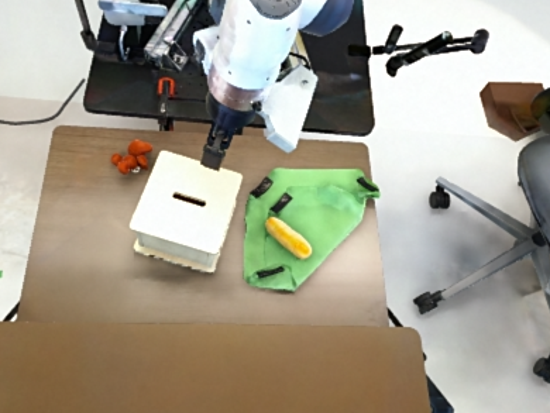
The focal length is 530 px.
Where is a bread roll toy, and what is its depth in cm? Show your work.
Position in the image: (295, 240)
Endpoints: (266, 220), (310, 254)
Span in pixels = sqrt((310 - 266)^2 + (254 - 220)^2) = 56 px
Physical span ≈ 9.9 cm
Distance from the camera = focal length * physical span / span in pixels = 530 * 9.9 / 56 = 93.7 cm
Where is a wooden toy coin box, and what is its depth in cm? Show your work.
Position in the image: (182, 222)
Endpoints: (141, 198), (228, 224)
Span in pixels = sqrt((228 - 141)^2 + (224 - 198)^2) = 91 px
Physical span ≈ 14.8 cm
Distance from the camera = focal length * physical span / span in pixels = 530 * 14.8 / 91 = 86.2 cm
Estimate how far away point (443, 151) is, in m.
2.005
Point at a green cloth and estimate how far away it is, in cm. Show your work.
Position in the image: (325, 198)
Endpoints: (259, 183), (331, 252)
Span in pixels = sqrt((331 - 259)^2 + (252 - 183)^2) = 100 px
Physical span ≈ 18.8 cm
Distance from the camera = focal length * physical span / span in pixels = 530 * 18.8 / 100 = 99.6 cm
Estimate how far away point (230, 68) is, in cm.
64.1
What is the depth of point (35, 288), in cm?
88.8
